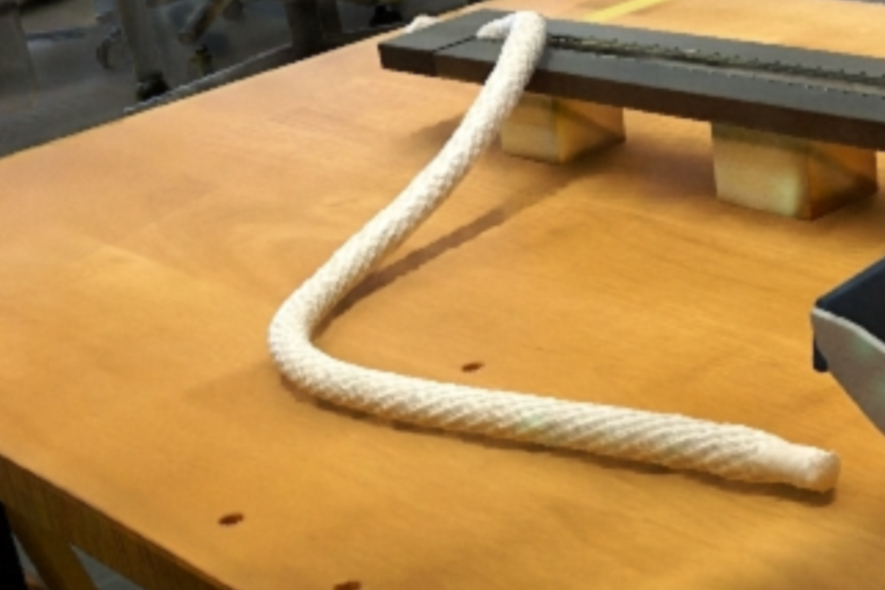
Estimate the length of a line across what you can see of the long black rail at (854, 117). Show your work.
True size ≈ 6.6 cm
Opposite edges: (843, 209), (862, 55)
Apparent size = sqrt((862 - 843)^2 + (209 - 55)^2) = 155 px
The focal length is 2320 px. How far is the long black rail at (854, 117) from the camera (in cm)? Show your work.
Depth = focal length * true size / apparent size = 2320 * 6.6 / 155 = 98.8 cm
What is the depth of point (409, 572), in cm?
72.8
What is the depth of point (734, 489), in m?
0.747
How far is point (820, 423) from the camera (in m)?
0.785
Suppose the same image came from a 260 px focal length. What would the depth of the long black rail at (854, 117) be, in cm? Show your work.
Depth = focal length * true size / apparent size = 260 * 6.6 / 155 = 11.1 cm
